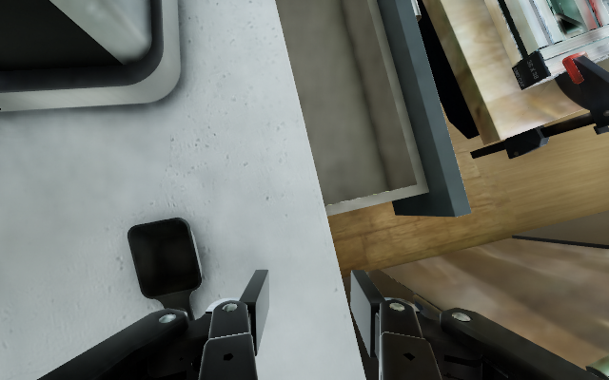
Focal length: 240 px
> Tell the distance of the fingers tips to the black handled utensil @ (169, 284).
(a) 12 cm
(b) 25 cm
a
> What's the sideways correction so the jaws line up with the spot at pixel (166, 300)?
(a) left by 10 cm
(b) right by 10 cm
a
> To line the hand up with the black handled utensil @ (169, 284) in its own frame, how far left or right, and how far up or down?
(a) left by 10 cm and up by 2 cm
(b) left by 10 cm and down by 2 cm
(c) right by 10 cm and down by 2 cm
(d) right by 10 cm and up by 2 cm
b
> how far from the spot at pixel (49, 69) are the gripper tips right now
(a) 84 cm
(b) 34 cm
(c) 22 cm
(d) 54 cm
c
